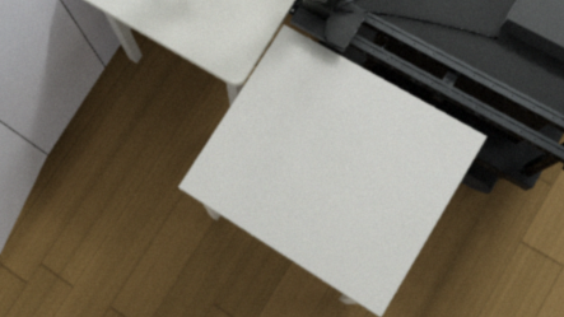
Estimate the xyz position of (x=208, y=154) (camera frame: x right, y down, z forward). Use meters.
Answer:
(-0.197, -0.010, 2.022)

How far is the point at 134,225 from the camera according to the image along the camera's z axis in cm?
272.4

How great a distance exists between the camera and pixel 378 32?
6.862 ft

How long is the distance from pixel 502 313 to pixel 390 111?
1002 millimetres

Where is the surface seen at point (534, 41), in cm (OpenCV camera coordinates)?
(63.8, -30.5, 206.7)

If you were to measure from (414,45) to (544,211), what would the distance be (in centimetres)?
100.2

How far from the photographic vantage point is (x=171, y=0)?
209.8 centimetres

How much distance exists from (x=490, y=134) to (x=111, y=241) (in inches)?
52.49

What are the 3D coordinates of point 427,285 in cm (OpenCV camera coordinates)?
(47.6, 42.4, 271.4)

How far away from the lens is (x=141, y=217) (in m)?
2.731

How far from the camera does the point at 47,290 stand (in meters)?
2.672

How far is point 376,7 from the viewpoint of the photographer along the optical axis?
2108 mm

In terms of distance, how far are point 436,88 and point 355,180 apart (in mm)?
315

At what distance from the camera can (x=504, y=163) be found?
2.544 m

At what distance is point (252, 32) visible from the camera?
208.5 cm

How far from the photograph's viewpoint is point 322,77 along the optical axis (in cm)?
207.0
